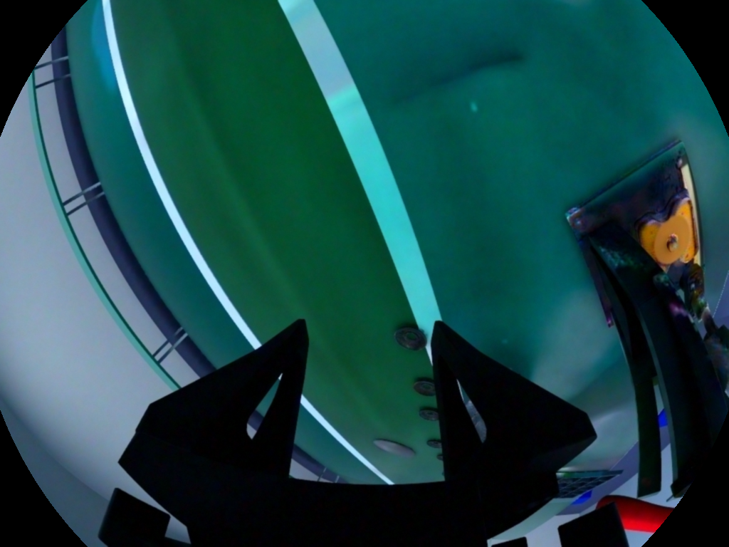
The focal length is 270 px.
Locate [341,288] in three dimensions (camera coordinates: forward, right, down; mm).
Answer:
(316, -27, 17)

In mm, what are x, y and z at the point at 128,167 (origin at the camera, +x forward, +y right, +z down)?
(370, -487, -220)

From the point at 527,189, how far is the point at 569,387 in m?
0.278

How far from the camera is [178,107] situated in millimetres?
251

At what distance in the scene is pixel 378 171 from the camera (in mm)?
217

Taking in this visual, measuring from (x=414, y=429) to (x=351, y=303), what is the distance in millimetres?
331

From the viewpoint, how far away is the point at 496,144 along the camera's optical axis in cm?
16.8

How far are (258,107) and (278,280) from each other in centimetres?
22.3

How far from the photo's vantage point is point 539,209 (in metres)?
0.180

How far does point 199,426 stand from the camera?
0.131ft

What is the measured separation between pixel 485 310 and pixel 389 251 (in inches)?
4.63

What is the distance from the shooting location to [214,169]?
28.8 cm

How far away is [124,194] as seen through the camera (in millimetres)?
434

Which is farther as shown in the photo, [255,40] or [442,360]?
[255,40]

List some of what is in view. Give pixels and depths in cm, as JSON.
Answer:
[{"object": "red-handled hand press", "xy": [628, 244], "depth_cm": 11.9}]

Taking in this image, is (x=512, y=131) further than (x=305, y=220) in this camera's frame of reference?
No

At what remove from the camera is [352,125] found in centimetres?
20.1

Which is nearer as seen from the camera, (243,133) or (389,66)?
(389,66)
